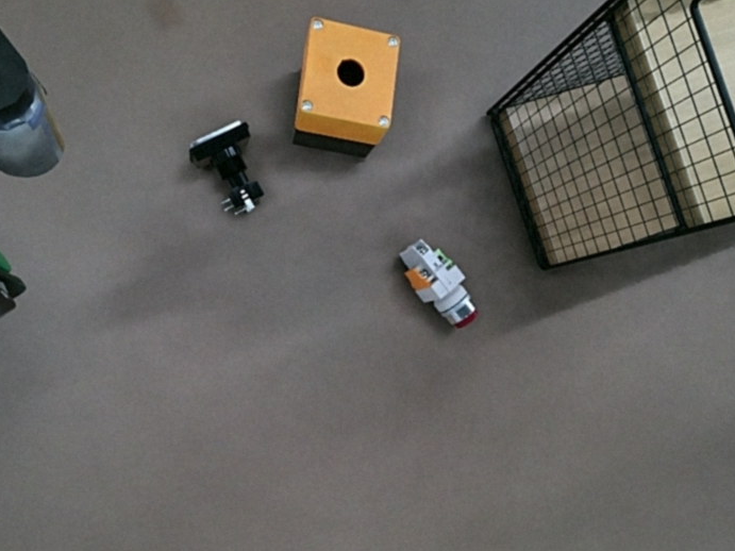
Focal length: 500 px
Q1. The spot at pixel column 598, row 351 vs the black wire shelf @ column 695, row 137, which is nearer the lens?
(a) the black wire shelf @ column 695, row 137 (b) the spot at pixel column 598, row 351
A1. (a) the black wire shelf @ column 695, row 137

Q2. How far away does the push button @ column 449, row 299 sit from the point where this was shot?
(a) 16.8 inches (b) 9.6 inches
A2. (a) 16.8 inches

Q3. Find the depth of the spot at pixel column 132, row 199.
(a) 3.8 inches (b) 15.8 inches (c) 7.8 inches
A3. (b) 15.8 inches

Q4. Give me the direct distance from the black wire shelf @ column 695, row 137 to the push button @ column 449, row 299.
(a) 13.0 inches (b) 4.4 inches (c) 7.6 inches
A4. (c) 7.6 inches

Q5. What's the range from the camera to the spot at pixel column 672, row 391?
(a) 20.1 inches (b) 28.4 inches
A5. (a) 20.1 inches

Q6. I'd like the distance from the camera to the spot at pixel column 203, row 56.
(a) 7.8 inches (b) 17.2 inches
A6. (b) 17.2 inches

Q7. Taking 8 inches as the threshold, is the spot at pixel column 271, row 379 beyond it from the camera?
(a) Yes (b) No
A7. (a) Yes

